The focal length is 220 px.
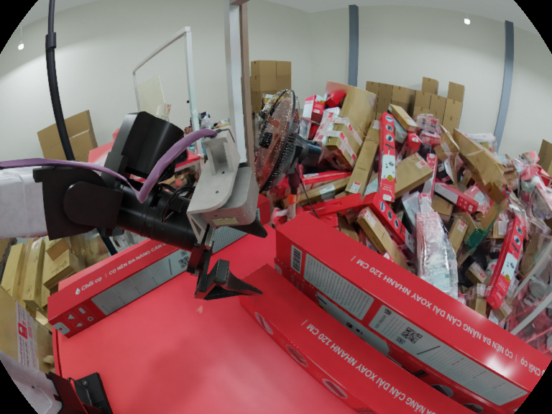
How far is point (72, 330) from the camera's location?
28.7cm

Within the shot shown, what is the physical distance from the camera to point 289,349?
0.311 metres

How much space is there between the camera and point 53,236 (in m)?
0.110

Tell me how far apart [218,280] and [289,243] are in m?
0.220

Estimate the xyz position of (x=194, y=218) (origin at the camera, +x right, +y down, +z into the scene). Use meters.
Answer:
(-0.061, 0.008, 0.155)

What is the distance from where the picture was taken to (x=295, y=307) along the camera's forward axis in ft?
1.109

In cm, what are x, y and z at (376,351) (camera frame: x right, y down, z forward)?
(15.4, 22.2, 25.7)

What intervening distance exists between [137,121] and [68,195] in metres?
0.097

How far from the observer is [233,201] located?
15.1 centimetres

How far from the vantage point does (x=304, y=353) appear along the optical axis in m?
0.269

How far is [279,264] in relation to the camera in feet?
1.422

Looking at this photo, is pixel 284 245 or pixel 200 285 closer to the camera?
pixel 200 285

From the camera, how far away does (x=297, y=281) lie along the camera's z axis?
1.331 feet

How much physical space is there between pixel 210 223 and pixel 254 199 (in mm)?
40

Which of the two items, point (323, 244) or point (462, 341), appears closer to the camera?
point (462, 341)

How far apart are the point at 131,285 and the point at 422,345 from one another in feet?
1.848

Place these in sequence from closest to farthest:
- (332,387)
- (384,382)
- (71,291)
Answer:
(384,382)
(332,387)
(71,291)
